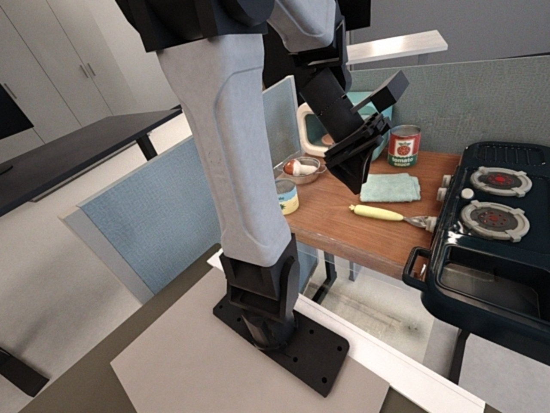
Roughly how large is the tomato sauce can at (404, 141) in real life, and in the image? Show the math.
Actual span ≈ 10.4 cm
Edges: (402, 167), (406, 125)
Span in pixels = √((406 - 402)² + (167 - 125)²) = 42 px
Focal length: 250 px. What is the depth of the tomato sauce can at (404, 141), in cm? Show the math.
Distance = focal length · actual span / span in pixels = 250 · 10.4 / 42 = 61.9 cm
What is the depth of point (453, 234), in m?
0.366
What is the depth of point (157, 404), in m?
0.305
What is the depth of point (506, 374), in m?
0.814
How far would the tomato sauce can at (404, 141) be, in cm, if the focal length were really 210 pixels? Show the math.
Distance = focal length · actual span / span in pixels = 210 · 10.4 / 42 = 52.0 cm
